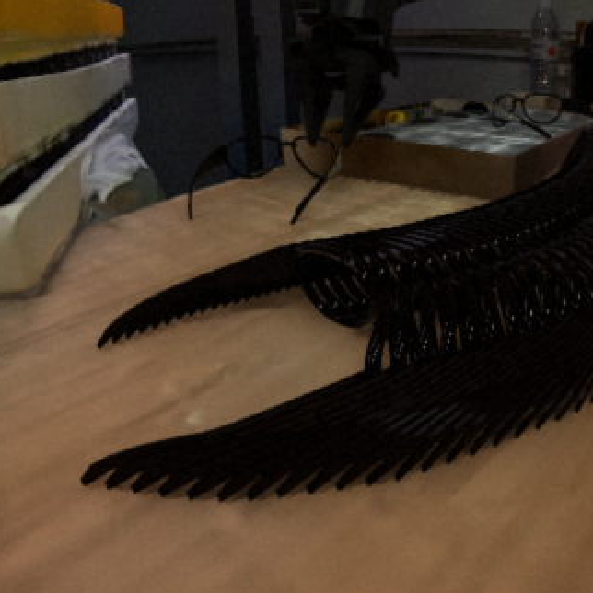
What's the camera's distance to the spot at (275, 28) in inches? 37 inches
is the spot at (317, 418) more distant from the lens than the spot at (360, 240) no
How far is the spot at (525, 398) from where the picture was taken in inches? 9 inches
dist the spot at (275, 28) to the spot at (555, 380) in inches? 36 inches
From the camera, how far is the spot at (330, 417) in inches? 8 inches
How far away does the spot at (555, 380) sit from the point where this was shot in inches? 9 inches
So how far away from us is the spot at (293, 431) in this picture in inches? 8 inches
